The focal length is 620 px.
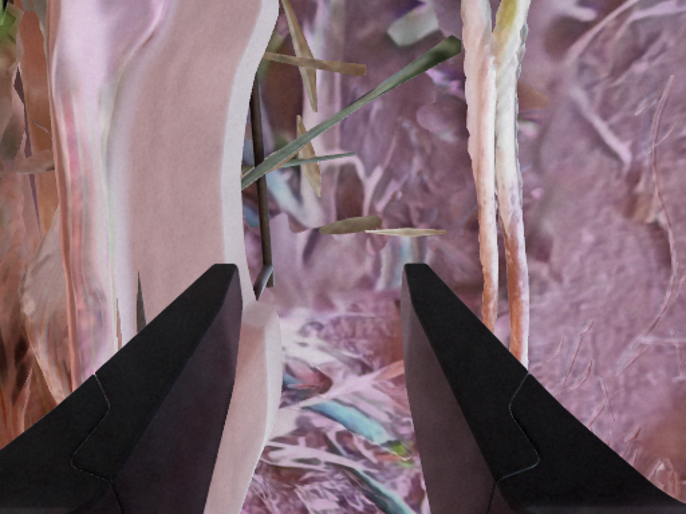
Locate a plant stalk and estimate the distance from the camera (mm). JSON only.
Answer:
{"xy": [483, 109], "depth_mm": 404}

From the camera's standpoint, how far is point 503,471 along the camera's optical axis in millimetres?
63

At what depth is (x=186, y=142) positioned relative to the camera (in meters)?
0.242

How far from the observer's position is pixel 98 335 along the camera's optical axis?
0.624ft

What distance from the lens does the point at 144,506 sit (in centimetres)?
7.0

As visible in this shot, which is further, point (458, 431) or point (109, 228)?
point (109, 228)

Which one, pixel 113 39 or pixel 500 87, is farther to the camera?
pixel 500 87

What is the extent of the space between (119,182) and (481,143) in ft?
0.924

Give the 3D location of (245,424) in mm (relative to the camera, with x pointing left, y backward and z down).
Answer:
(44, -279, 76)

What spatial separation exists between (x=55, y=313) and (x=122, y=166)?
0.090 metres

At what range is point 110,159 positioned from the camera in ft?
0.577

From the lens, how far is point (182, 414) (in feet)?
0.265

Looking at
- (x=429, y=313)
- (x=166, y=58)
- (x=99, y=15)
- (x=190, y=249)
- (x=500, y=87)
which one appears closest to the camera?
(x=429, y=313)

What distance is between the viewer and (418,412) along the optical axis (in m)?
0.096

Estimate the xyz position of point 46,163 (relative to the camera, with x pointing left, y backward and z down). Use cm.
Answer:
(9.9, -20.5, -3.1)

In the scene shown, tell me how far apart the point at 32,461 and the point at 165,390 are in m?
0.016

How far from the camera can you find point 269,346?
1.082 ft

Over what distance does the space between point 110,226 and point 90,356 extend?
43mm
